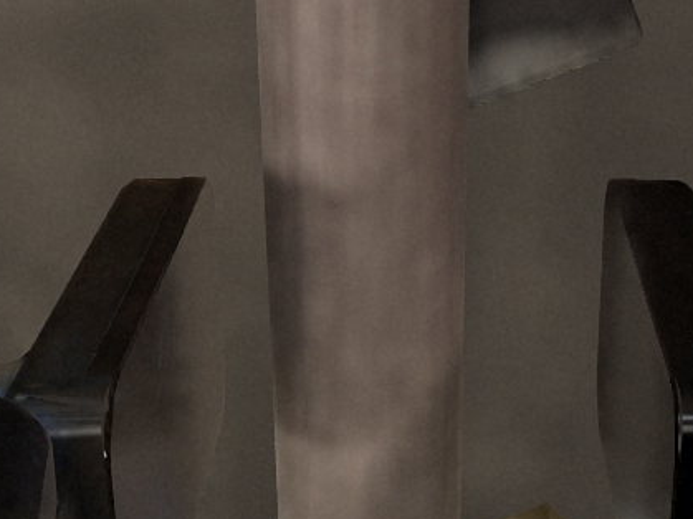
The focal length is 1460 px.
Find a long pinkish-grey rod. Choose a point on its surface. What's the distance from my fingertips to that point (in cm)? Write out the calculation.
Where the fingertips would meet: at (409, 285), depth ~ 12.0 cm
Long pinkish-grey rod: at (389, 154), depth ~ 10.6 cm
Forward = object depth - fingertip depth = 10.6 - 12.0 = -1.4 cm
Right of the fingertips ~ -0.1 cm
Down from the fingertips ~ -1.2 cm
Straight-line distance = sqrt(forward**2 + right**2 + down**2) = sqrt((-1.4)**2 + (-0.1)**2 + (-1.2)**2) = 1.8 cm
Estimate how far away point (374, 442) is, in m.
0.114
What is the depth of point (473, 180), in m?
0.146
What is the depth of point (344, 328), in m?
0.111
